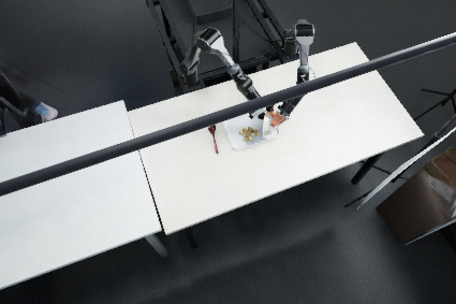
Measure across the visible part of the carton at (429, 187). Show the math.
Physical span ≈ 28.1 cm
Edges: (418, 171), (450, 217)
Span in pixels = sqrt((450 - 418)^2 + (217 - 171)^2) = 56 px
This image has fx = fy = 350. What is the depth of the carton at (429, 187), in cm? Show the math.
Depth = focal length * physical span / span in pixels = 350 * 28.1 / 56 = 175.6 cm
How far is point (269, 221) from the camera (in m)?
2.341
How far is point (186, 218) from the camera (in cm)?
156.5
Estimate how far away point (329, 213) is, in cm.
238.1
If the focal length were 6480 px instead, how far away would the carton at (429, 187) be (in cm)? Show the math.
Depth = focal length * physical span / span in pixels = 6480 * 28.1 / 56 = 3251.6 cm
